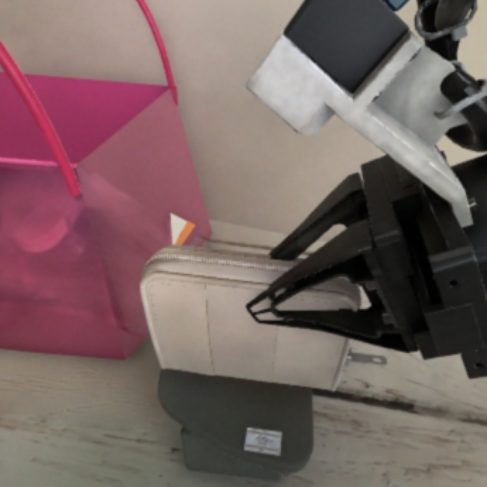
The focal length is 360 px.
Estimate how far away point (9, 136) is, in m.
0.46
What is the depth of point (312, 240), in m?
0.18
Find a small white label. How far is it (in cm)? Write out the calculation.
Position in the image: (257, 441)
Endpoints: (245, 438), (280, 444)
Span in the image = sqrt((280 - 245)^2 + (444 - 438)^2) = 36 px
True span: about 2.1 cm
Depth = focal length * true span / span in the image = 360 * 2.1 / 36 = 21.0 cm
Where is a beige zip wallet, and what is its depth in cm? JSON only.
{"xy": [212, 291], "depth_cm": 17.9}
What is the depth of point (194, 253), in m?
0.19
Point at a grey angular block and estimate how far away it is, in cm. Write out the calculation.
Position in the image: (208, 415)
Endpoints: (172, 418), (313, 437)
Span in the image = sqrt((313 - 172)^2 + (437 - 418)^2) = 142 px
True span: about 9.0 cm
Depth = focal length * true span / span in the image = 360 * 9.0 / 142 = 22.8 cm
